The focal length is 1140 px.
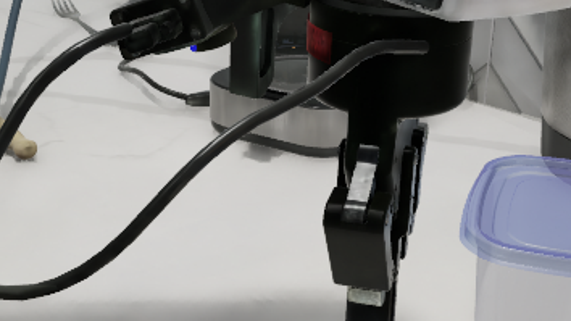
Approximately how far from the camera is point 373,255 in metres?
0.499

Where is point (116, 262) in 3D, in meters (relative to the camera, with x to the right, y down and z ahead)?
(-0.111, 0.067, 0.763)

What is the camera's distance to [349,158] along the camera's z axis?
19.66 inches

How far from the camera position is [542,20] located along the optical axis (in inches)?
40.30

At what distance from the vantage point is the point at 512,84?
1065mm

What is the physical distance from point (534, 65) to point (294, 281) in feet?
1.342

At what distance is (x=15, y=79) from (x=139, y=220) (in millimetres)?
750

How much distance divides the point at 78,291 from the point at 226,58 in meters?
0.516

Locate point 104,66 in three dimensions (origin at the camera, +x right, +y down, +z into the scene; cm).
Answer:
(-18.1, -9.3, 115.8)

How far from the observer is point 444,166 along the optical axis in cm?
93.9

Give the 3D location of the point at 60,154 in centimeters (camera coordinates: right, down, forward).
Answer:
(-18.1, -0.5, 93.7)

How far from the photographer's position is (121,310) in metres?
0.703

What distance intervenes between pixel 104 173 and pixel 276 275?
0.698 feet

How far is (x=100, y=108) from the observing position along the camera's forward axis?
104.2 cm

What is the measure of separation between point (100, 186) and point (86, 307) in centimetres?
18.8

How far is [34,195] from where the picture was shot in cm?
85.8

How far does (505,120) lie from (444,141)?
0.294 feet

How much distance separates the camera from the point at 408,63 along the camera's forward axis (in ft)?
1.592
